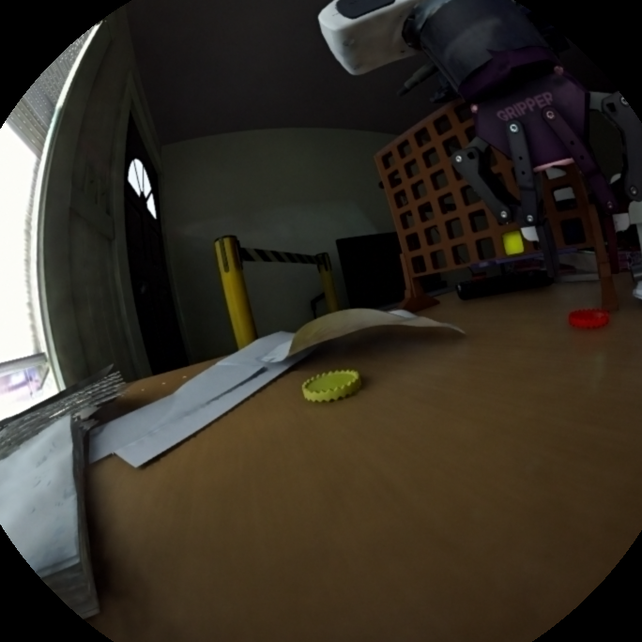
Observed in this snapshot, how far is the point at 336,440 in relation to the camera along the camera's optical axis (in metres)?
0.089

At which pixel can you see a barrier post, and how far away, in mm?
[235,274], 666 mm

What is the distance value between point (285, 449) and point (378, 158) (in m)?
0.389

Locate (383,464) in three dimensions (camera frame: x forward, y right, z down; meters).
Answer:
(0.069, 0.019, 0.043)

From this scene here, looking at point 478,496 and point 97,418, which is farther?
point 97,418

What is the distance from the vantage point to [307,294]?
203.7cm

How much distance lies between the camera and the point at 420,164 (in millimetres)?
275

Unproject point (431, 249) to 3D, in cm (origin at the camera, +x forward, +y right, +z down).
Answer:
(30.5, 14.1, -9.3)

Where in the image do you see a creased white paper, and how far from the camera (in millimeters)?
[192,397], 175 millimeters

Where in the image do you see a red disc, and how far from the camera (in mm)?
[587,316], 109 mm

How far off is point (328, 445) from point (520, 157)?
0.179 metres

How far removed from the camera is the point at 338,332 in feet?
0.576

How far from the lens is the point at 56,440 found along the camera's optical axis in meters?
0.080

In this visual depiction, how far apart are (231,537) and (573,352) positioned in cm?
16.1

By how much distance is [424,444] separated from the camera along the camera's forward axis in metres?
0.072

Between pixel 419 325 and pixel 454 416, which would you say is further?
pixel 419 325

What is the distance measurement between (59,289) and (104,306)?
0.261 m

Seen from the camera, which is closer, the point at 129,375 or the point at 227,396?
the point at 227,396

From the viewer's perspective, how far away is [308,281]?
2.039 metres

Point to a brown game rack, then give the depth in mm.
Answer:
[450, 242], 276 mm

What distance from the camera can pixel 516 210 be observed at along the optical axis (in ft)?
0.418
